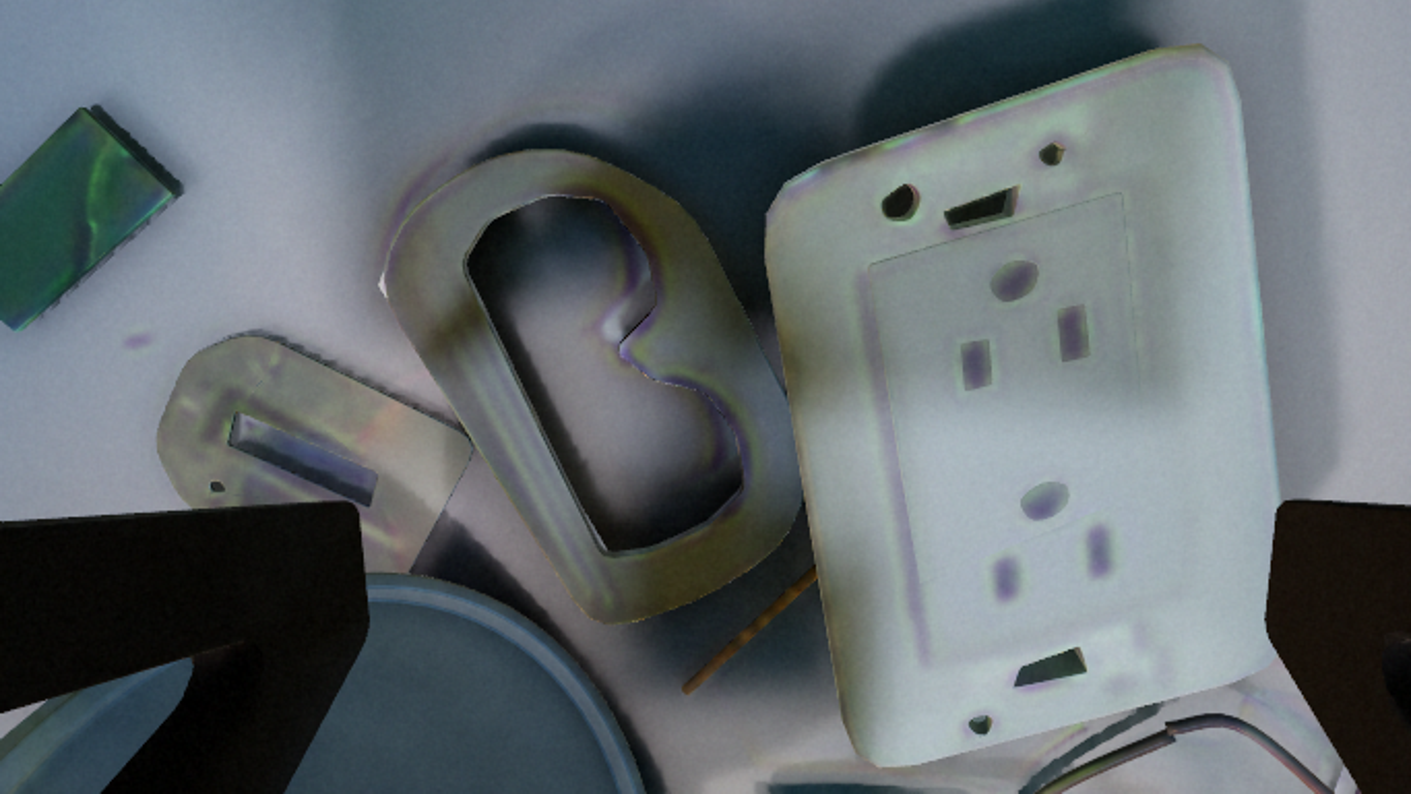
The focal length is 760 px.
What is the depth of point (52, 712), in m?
0.093
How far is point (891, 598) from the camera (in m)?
0.133
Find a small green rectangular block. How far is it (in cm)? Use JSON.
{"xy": [98, 207], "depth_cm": 14.4}
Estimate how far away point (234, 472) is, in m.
0.154
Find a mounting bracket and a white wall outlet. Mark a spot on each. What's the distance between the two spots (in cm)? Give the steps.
Mounting bracket: at (412, 453), depth ~ 15.4 cm
White wall outlet: at (996, 592), depth ~ 13.3 cm
Offset in the image plane ~ 11.4 cm
Depth offset = 15.4 - 13.3 = 2.1 cm
Distance = sqrt(offset in the image plane**2 + depth offset**2) = sqrt(11.4**2 + 2.1**2) = 11.6 cm
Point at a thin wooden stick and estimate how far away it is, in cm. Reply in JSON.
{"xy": [753, 631], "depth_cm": 16.0}
